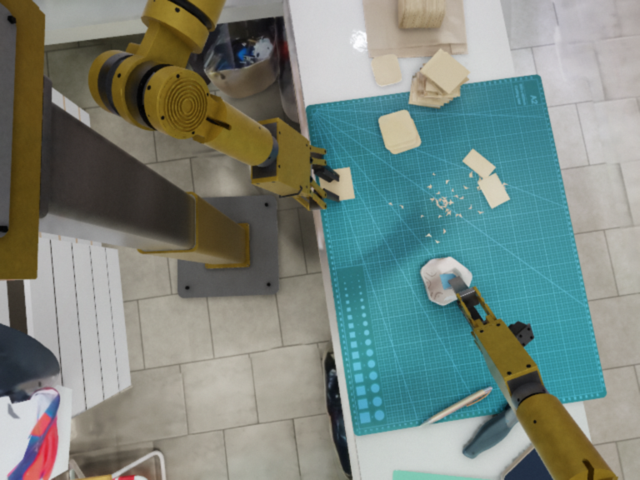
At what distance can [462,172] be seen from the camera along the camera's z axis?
733 millimetres

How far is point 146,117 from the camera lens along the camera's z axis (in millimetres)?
368

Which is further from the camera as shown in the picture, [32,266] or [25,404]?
[25,404]

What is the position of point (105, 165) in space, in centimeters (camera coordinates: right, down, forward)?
(-32.6, -11.3, 60.2)

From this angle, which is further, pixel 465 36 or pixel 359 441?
pixel 465 36

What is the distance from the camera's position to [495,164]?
2.411 feet

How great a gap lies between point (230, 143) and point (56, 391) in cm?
98.9

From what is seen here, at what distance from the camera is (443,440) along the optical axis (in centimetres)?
68.8

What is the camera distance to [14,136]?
1.320 feet

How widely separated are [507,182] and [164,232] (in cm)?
68.6

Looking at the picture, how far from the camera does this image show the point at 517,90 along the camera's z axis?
75.0 centimetres

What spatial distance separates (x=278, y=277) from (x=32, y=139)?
4.438 ft

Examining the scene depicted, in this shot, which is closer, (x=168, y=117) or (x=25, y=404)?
(x=168, y=117)

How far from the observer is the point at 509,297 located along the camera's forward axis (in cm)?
71.0

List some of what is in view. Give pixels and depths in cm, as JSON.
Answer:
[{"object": "rotary cutter", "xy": [488, 439], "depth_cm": 67.2}, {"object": "rounded card", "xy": [385, 66], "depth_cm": 75.1}, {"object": "white corner punch", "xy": [435, 282], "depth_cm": 68.8}]

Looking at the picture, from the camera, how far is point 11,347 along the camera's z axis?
38.44 inches

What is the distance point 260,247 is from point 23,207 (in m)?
1.35

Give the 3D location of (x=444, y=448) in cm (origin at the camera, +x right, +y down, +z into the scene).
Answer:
(21.6, 36.2, 68.6)
